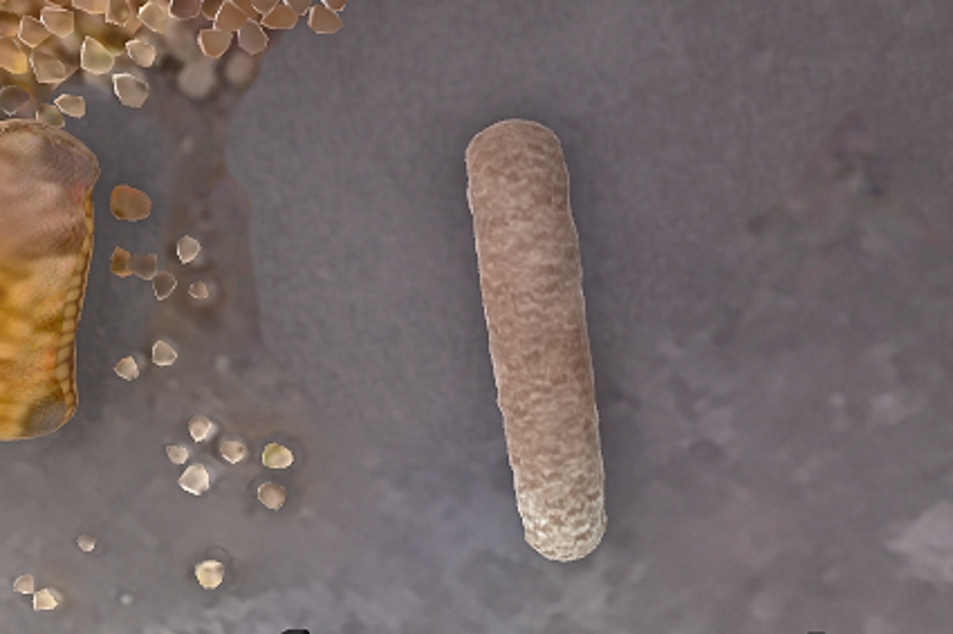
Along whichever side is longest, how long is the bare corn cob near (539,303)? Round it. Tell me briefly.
11 cm end to end.

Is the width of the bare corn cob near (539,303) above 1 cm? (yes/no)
Yes.

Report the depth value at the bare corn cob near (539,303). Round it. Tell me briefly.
About 21 cm.

